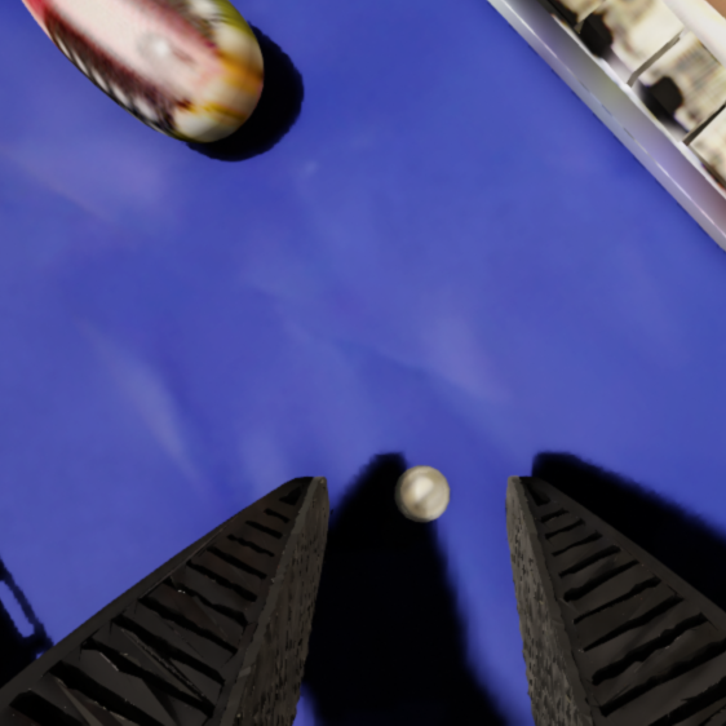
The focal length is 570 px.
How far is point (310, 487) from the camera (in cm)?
8.6
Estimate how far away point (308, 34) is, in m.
0.13
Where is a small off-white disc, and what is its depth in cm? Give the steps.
Location: (411, 487)
Edges: (422, 465), (422, 521)
Span in the image = 521 - 465 = 56 px
Physical span: about 1.2 cm
Depth = focal length * physical span / span in the image = 570 * 1.2 / 56 = 12.2 cm
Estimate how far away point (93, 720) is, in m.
0.05
